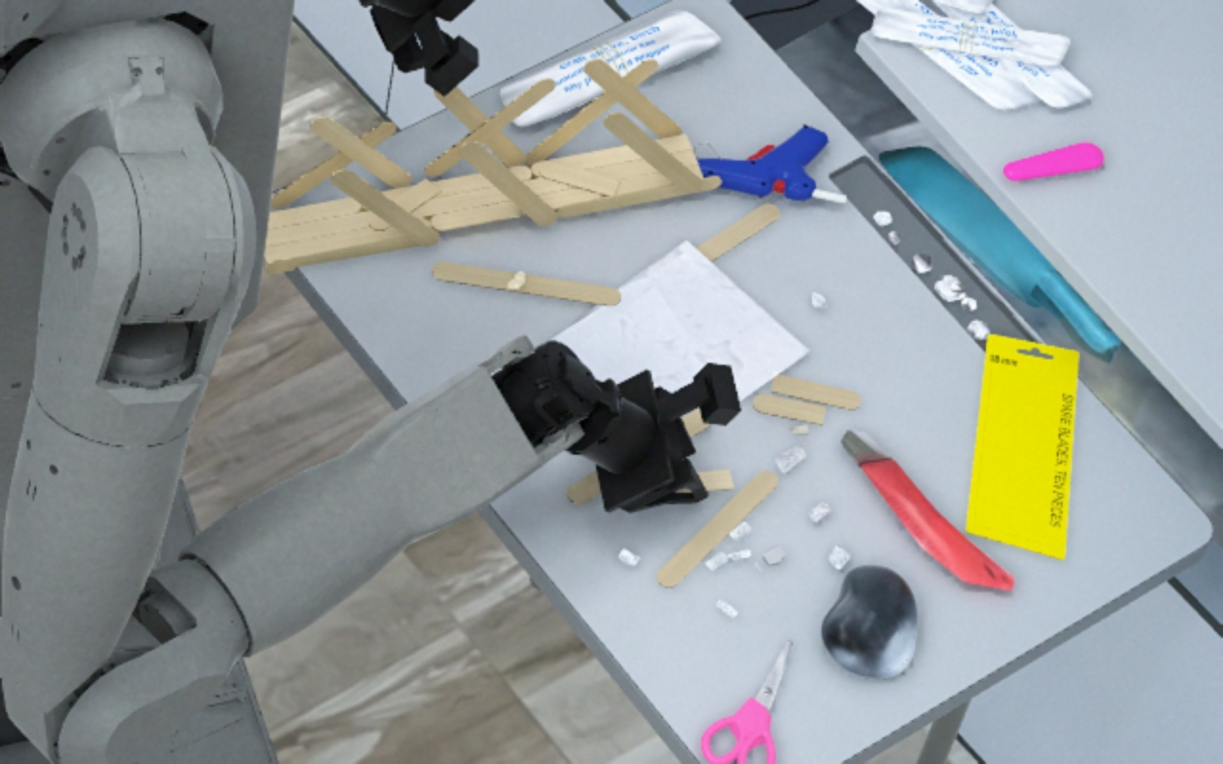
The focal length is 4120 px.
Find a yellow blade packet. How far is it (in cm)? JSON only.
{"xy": [1008, 424], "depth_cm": 347.8}
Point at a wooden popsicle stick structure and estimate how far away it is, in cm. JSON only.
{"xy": [622, 180], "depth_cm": 355.0}
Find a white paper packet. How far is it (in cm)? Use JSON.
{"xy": [956, 31], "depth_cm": 354.8}
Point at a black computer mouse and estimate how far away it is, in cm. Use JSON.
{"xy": [868, 602], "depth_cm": 331.7}
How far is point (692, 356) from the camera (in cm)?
347.3
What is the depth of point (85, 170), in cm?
274.5
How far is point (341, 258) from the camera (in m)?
3.482
